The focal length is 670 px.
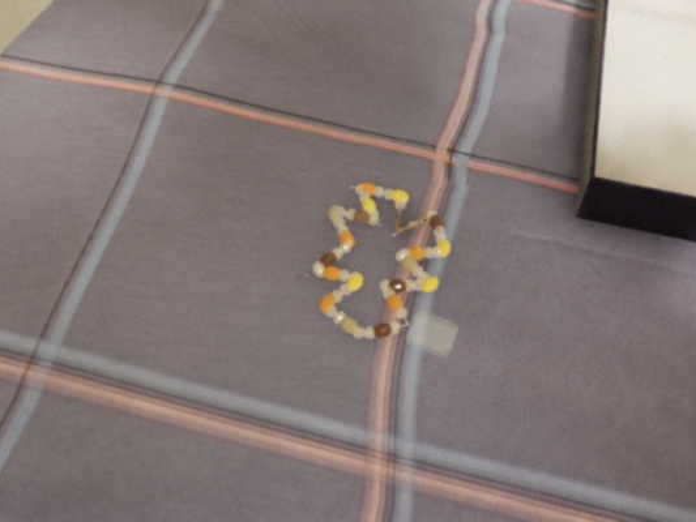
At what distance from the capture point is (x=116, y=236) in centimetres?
35.0

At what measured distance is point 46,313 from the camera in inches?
12.86

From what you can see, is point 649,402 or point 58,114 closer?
point 649,402

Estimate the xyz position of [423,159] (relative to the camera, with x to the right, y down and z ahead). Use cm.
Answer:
(4.3, -5.8, 38.2)

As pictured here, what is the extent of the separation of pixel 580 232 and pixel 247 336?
0.18m

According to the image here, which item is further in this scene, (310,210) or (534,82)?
(534,82)

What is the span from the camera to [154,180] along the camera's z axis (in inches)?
14.52

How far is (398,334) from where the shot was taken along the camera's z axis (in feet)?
1.06

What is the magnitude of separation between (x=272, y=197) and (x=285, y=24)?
0.464 ft

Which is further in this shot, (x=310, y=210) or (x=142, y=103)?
(x=142, y=103)

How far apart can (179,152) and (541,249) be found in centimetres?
20.6

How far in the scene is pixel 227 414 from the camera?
30.0cm

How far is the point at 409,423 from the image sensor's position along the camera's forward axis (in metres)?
0.30

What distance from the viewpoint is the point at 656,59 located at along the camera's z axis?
0.43 meters

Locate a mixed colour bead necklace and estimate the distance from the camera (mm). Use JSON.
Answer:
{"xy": [428, 333], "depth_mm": 318}

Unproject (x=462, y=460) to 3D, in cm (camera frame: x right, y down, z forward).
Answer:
(5.0, 8.7, 29.0)

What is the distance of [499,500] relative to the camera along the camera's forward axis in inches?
11.09

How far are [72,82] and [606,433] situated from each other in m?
0.35
